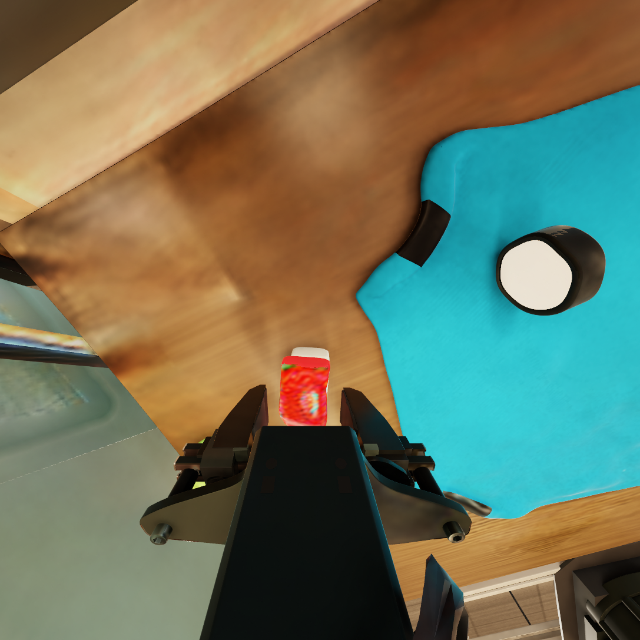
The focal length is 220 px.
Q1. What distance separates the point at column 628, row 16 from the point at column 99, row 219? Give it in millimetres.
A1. 276 mm

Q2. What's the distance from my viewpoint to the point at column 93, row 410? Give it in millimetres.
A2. 281 mm

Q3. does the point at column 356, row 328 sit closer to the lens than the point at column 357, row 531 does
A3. nope

